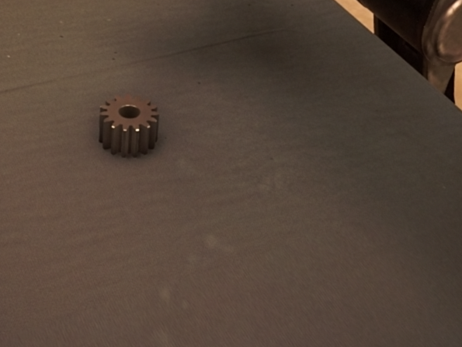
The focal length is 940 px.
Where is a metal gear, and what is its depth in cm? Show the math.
Location: (130, 118)
Edge pixels: (127, 155), (130, 95)
Span in the image = √((130 − 127)² + (155 − 95)²) = 60 px
Real span ≈ 4.5 cm
Depth = focal length × real span / span in the image = 940 × 4.5 / 60 = 70.5 cm
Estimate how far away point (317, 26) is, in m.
0.824
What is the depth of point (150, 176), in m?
0.648
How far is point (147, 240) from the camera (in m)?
0.598
